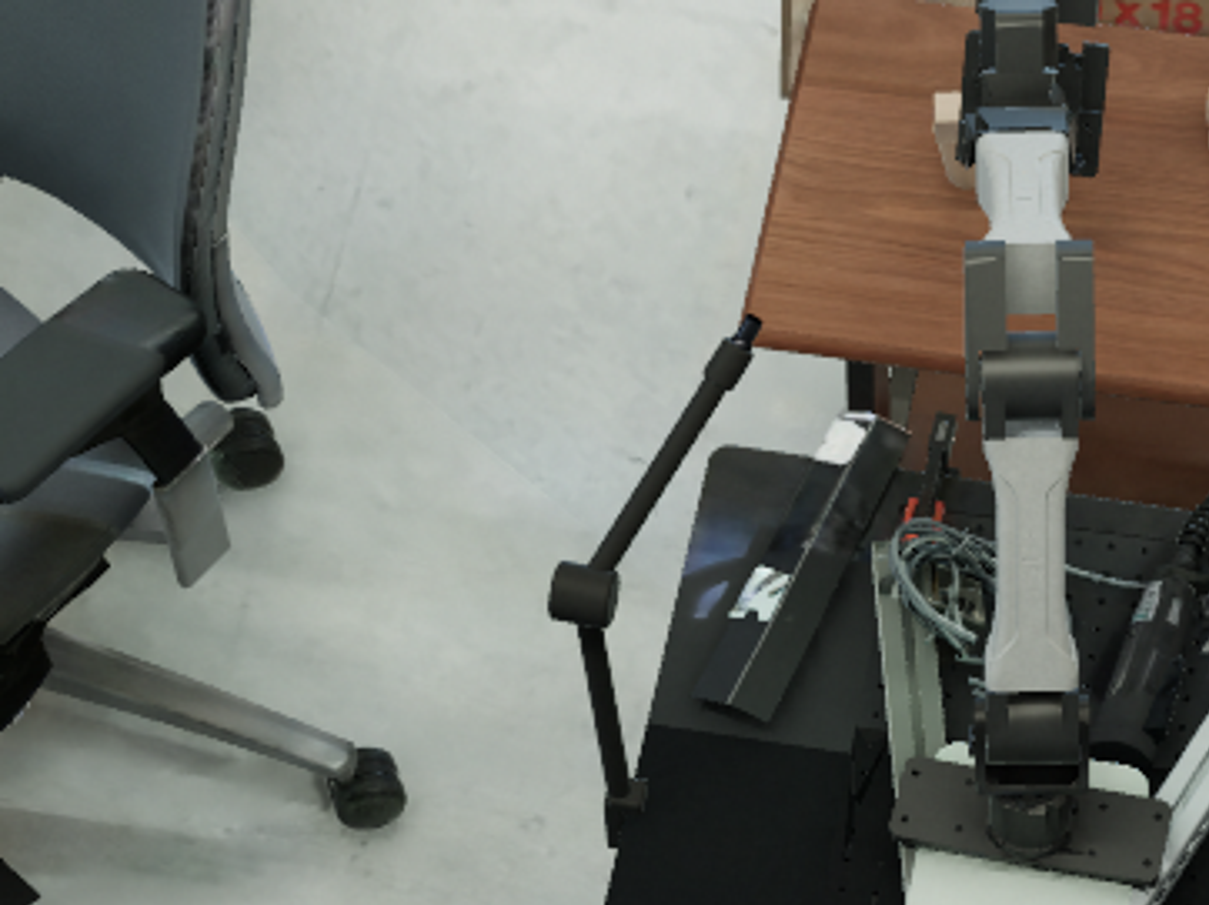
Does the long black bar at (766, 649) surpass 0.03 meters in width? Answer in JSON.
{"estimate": true}
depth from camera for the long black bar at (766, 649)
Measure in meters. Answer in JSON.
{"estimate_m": 4.44}
